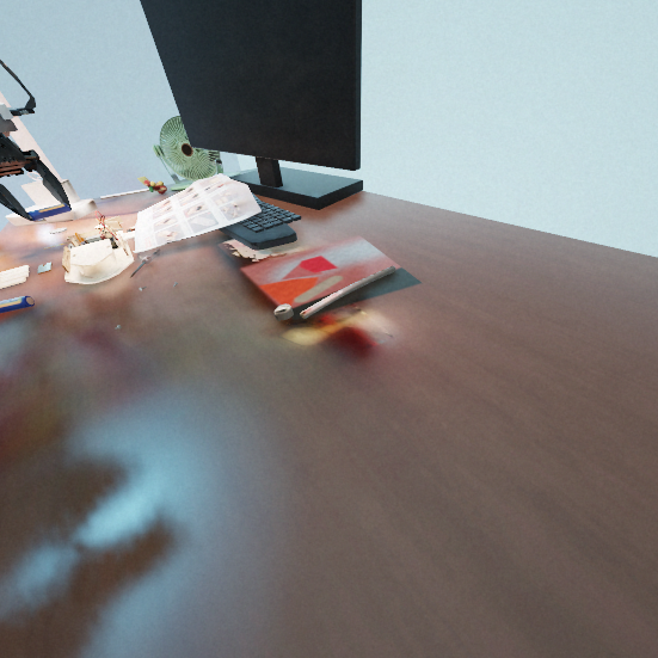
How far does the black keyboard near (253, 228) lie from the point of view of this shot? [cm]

43.6

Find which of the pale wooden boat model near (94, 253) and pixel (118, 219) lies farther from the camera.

pixel (118, 219)

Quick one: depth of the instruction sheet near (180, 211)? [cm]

51.9

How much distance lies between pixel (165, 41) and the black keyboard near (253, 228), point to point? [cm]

47.2

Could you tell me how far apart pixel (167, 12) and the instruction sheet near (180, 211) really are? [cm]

36.5

